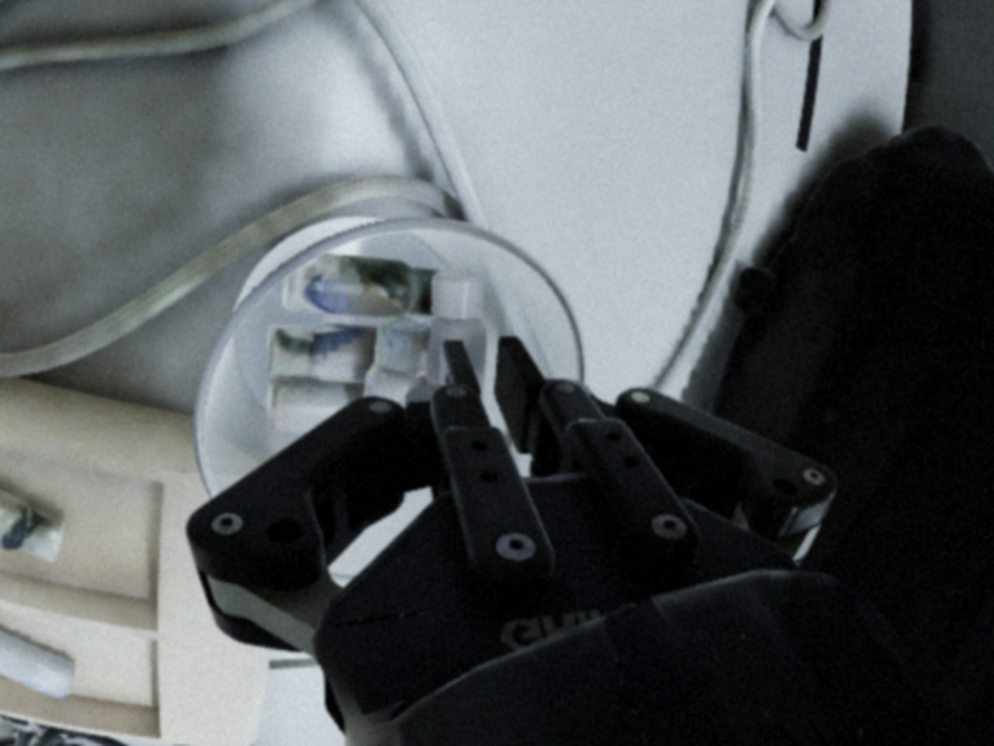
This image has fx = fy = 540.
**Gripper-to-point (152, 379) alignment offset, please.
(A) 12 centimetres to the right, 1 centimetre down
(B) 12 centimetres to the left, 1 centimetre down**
B

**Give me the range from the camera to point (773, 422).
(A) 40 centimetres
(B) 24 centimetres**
B

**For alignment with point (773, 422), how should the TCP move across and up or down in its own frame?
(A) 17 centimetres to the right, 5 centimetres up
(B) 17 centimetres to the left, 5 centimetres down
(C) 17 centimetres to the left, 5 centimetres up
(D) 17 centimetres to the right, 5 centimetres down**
D

